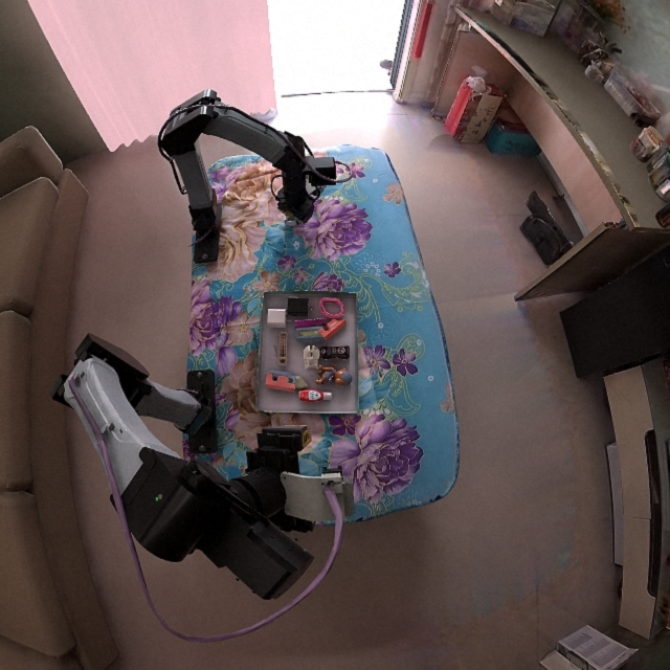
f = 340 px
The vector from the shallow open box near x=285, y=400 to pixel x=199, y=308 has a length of 33.2 centimetres.
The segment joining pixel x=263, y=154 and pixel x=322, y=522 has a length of 82.0 centimetres.
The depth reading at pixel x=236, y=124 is 54.1 centimetres.
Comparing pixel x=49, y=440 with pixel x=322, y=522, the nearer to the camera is pixel x=322, y=522.
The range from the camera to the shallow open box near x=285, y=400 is 78.4 centimetres.
